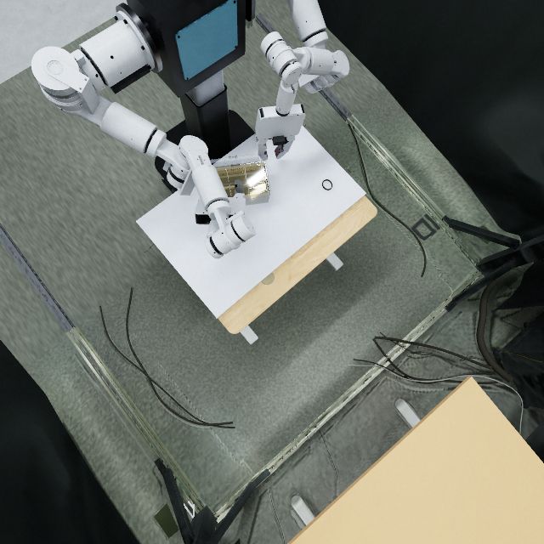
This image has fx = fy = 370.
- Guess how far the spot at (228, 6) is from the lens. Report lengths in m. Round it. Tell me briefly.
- Around 1.0 m.
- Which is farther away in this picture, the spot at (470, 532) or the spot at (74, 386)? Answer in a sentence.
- The spot at (74, 386) is further.
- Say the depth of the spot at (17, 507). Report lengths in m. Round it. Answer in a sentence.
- It's 1.2 m away.
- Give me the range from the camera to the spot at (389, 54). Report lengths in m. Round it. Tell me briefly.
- 2.1 m.
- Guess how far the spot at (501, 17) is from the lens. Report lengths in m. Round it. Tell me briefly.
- About 1.5 m.
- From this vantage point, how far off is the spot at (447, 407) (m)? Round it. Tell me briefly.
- Roughly 1.2 m.
